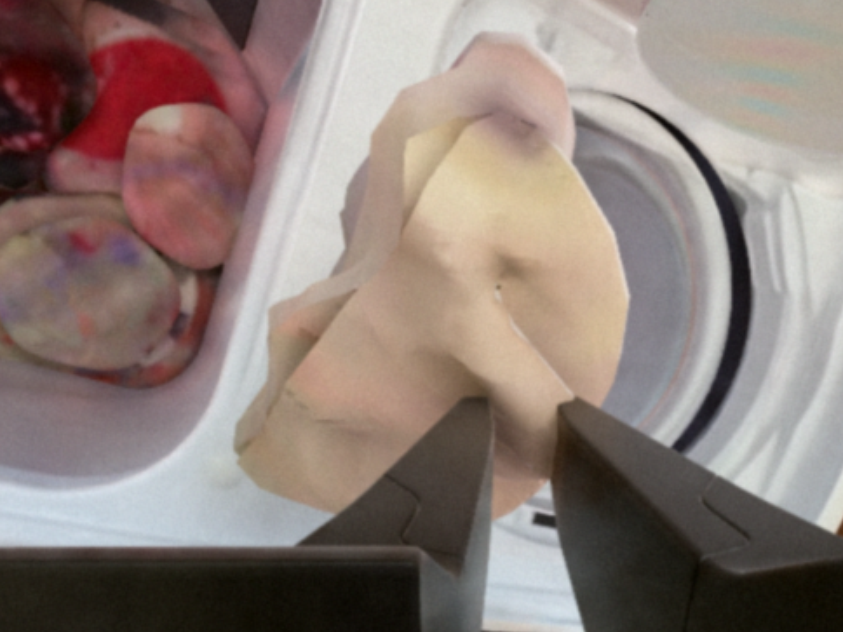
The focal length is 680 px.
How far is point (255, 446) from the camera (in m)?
0.17
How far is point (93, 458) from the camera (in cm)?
30.1
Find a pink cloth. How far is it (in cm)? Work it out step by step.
Location: (171, 197)
Opposite edges: (165, 253), (204, 104)
Apparent size = √((204 - 165)² + (253 - 104)²) = 154 px
Real size ≈ 11.7 cm
Distance = focal length · real size / apparent size = 680 · 11.7 / 154 = 51.7 cm
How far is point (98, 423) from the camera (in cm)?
37.3
